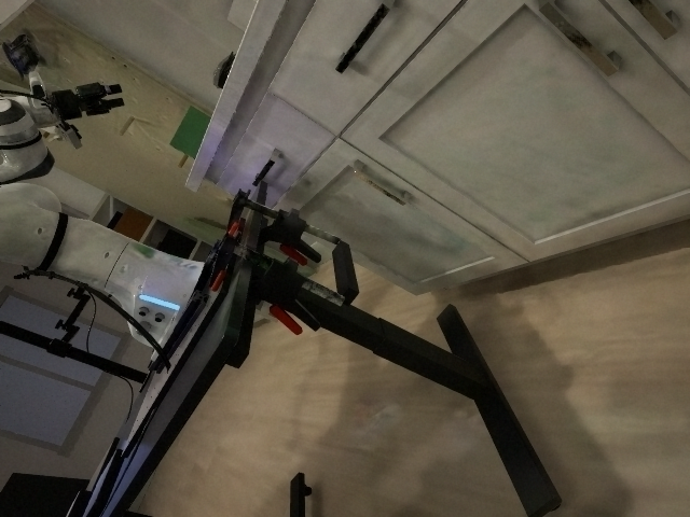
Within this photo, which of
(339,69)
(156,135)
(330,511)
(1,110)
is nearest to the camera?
(339,69)

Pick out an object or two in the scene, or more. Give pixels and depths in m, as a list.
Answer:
- drawer [342, 78]: 0.723 m

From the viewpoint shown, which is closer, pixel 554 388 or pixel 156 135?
pixel 554 388

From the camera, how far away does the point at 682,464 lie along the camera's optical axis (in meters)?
0.715

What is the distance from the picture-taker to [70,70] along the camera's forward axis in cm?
191.5

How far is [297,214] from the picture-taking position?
0.873m

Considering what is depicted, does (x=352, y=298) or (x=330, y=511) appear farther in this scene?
(x=330, y=511)

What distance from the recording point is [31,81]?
1029 millimetres

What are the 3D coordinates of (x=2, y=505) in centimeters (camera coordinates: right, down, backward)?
(-94.1, 68.0, -115.3)

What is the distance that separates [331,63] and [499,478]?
98.4 cm

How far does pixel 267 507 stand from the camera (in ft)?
6.389

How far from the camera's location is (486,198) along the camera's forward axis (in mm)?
904

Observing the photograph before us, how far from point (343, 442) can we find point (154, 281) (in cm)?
116.9

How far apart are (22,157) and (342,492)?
1.425m

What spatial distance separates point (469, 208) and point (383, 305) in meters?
1.028

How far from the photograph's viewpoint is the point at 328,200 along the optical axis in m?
1.096

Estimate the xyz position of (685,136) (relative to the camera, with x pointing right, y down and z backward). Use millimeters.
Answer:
(514, -185, -634)

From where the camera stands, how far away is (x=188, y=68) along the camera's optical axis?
5.611 ft
